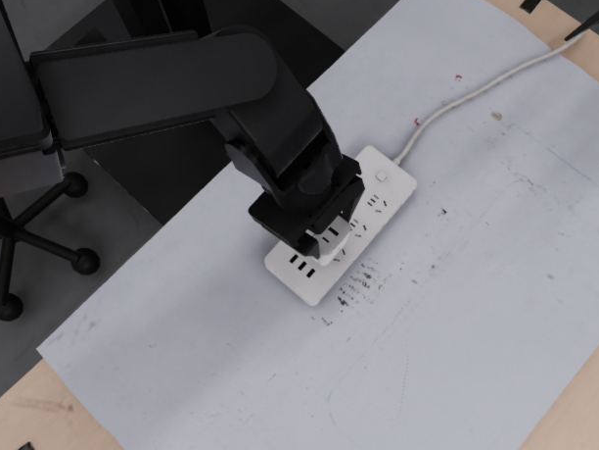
Q: How far away from the viewer does pixel <361, 228> sit? Measure in mm.
A: 582 mm.
Q: Say the depth of pixel <479, 51>. Measure in mm.
A: 690 mm.
Q: Is pixel <163, 173> more remote from the camera than pixel <461, 131>? Write 1 for yes and 0 for no.
A: 1
Q: the depth at pixel <388, 70>? Measure in mm.
A: 680 mm.
